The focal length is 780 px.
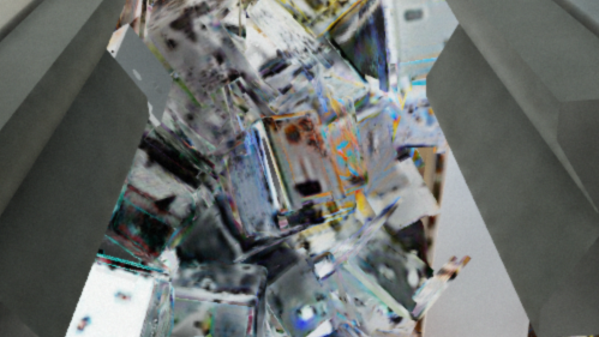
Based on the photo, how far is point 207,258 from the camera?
287mm

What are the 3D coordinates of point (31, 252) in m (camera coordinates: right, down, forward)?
(-0.024, 0.007, 0.069)

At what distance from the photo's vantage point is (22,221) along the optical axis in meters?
0.07

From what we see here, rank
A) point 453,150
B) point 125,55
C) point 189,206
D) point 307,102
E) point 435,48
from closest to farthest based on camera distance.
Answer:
1. point 453,150
2. point 125,55
3. point 435,48
4. point 307,102
5. point 189,206

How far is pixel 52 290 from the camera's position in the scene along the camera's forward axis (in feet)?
0.22

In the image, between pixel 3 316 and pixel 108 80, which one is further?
pixel 108 80

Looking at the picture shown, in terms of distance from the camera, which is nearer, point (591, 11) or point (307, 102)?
point (591, 11)

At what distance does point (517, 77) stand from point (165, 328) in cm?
20.1

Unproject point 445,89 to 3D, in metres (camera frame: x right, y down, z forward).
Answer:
(0.019, -0.010, 0.103)

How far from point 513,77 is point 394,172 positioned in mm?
218

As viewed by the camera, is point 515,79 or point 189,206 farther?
point 189,206

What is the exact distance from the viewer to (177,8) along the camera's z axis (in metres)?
0.25

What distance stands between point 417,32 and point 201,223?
10.5 centimetres

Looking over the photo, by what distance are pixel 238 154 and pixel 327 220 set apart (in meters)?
0.04

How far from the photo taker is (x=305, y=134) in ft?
0.82

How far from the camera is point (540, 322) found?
6.4cm

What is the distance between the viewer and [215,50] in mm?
250

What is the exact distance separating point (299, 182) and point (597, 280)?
0.604 feet

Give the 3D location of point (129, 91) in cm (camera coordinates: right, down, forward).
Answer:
(-2.4, -1.1, 10.8)

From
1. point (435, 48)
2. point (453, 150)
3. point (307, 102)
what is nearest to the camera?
point (453, 150)

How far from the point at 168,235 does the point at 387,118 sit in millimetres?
92

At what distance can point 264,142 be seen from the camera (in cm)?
26.1

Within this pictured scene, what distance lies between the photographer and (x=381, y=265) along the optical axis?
292 mm
